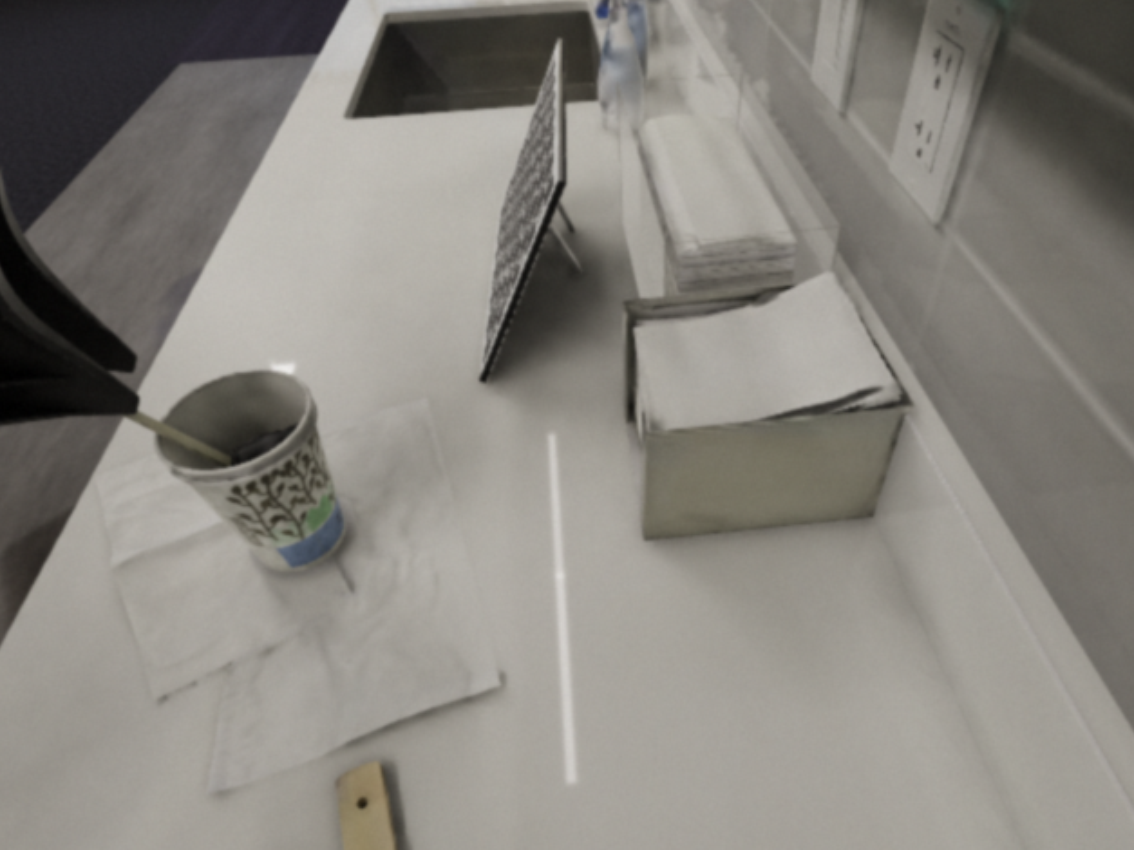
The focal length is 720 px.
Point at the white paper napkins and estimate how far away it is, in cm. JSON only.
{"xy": [183, 552], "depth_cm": 50.9}
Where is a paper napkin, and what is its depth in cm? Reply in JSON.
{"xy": [384, 494], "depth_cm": 54.9}
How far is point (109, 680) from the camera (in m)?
0.449
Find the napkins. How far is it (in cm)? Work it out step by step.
Pixel: (807, 366)
Edges: (642, 389), (868, 333)
Span in pixels = √((868 − 642)² + (389 − 333)²) = 233 px
True span ≈ 15.8 cm
Distance from the camera = focal length × true span ÷ span in pixels = 720 × 15.8 ÷ 233 = 48.8 cm
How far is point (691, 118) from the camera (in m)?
0.718
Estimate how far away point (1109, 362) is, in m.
0.305
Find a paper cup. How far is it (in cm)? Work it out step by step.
Pixel: (295, 487)
Edges: (196, 388), (345, 531)
Span in pixels = √((345 − 196)² + (531 − 388)²) = 207 px
True span ≈ 13.5 cm
Distance from the camera = focal length × true span ÷ span in pixels = 720 × 13.5 ÷ 207 = 47.0 cm
